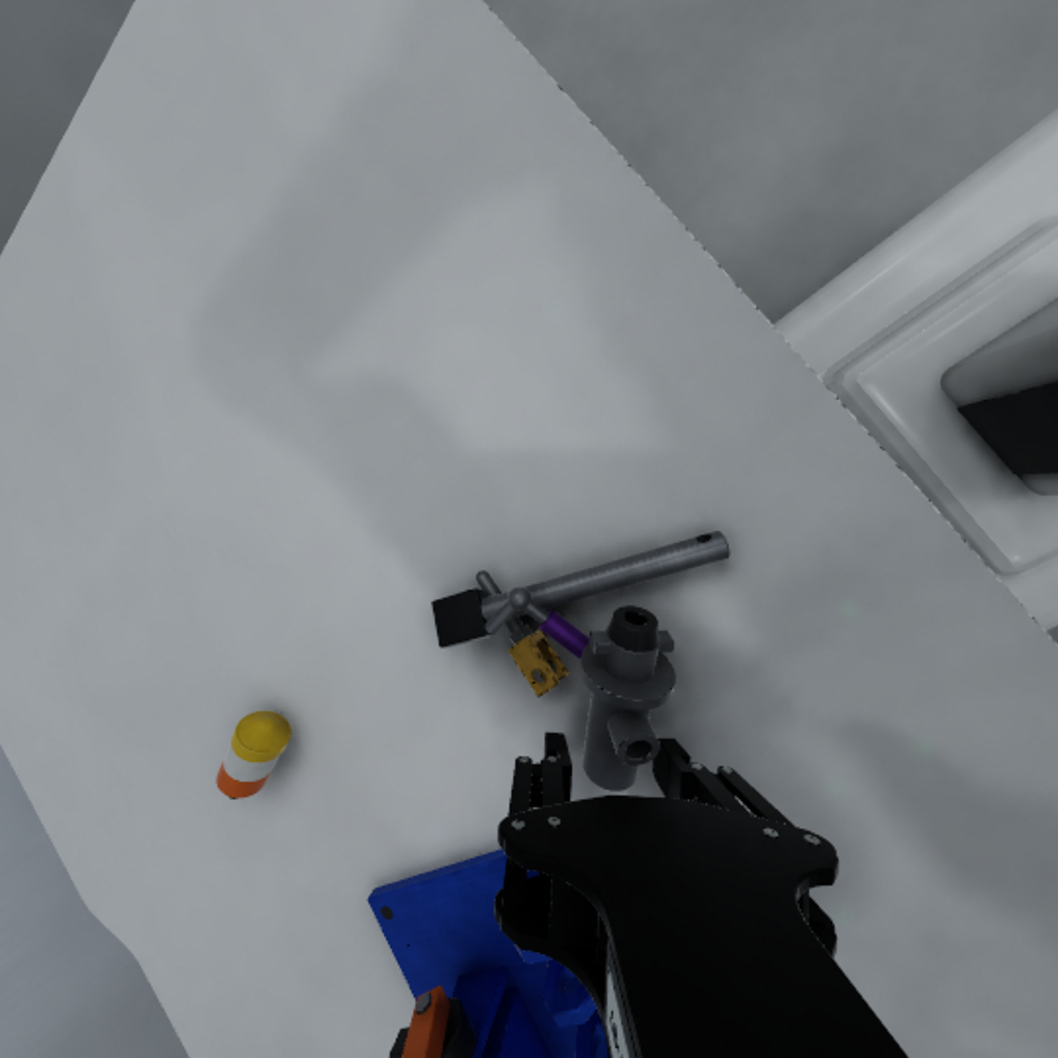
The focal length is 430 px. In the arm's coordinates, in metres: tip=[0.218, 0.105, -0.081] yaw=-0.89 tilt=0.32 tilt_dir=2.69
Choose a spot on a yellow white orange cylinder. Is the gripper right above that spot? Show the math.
Yellow white orange cylinder: pixel (249, 770)
Spot straight below the gripper: (609, 747)
Offset right in the picture ≈ -0.190 m
Offset up in the picture ≈ -0.051 m
Picture right, in the arm's axes = (cos(yaw), sin(yaw)) = (cos(-0.89), sin(-0.89)) = (0.629, -0.777)
Picture up, in the arm's axes = (-sin(yaw), cos(yaw)) = (0.777, 0.629)
Move = offset right · picture right + offset up · picture up = -0.190 · (0.629, -0.777) + (-0.051) · (0.777, 0.629) = (-0.159, 0.116) m
Target = tip + move = (0.218, 0.105) + (-0.159, 0.116) = (0.059, 0.221) m
Length of the move = √((-0.159)² + 0.116²) = 0.197 m
Lined up (within 0.02 m)? 0.197 ≥ 0.02, so no
